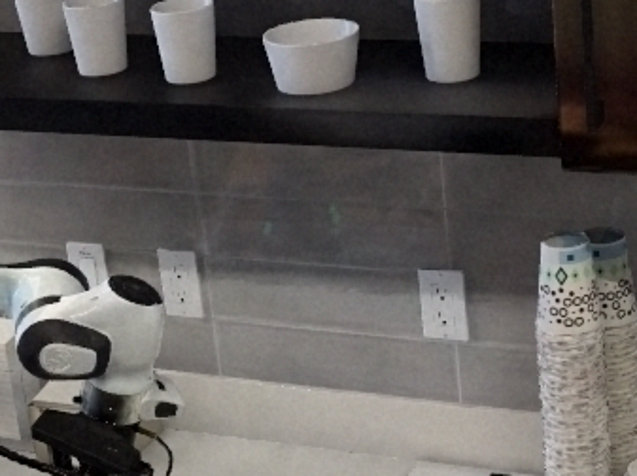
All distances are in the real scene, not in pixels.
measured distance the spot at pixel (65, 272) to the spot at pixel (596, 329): 68 cm
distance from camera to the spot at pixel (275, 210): 266 cm
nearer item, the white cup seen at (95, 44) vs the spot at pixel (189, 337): The white cup seen at (95, 44)
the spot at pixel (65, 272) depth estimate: 223 cm
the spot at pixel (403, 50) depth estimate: 242 cm
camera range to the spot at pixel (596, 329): 229 cm
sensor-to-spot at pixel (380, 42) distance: 246 cm
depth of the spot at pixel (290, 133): 224 cm
